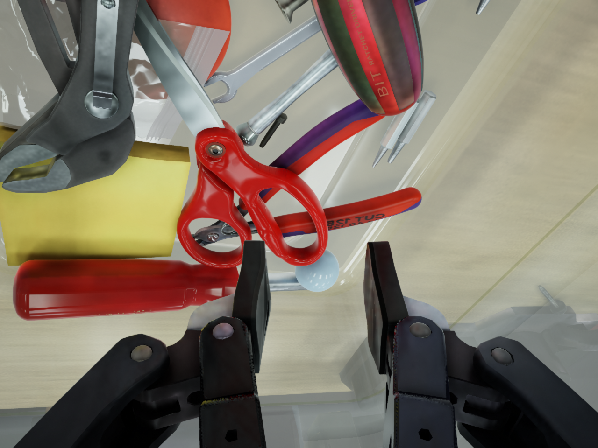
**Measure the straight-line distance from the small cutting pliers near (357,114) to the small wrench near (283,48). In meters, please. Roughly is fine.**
Approximately 0.04 meters.

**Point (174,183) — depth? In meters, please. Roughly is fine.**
It's about 0.21 meters away.

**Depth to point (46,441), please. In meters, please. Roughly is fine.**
Roughly 0.09 meters from the viewpoint.

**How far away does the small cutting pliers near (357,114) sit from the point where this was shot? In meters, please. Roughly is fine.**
Depth: 0.20 meters.

